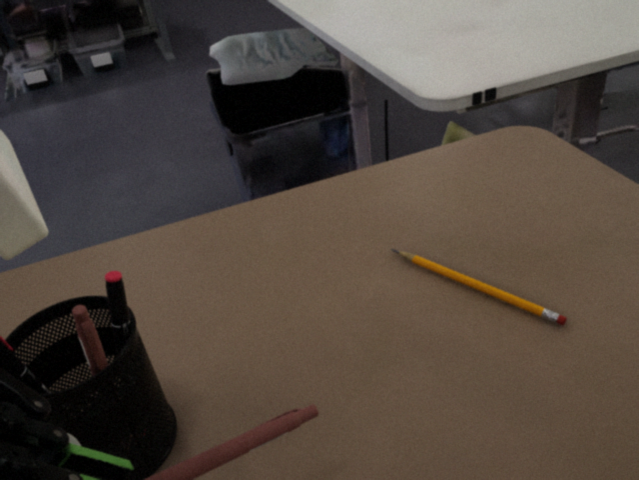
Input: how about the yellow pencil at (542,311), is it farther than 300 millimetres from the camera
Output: Yes.
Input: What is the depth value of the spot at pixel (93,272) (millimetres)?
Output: 580 millimetres.
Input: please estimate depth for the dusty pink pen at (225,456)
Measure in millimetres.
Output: 307 millimetres.
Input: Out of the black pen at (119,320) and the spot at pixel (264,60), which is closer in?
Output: The black pen at (119,320).
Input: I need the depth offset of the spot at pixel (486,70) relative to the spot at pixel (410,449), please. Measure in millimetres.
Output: 529 millimetres.
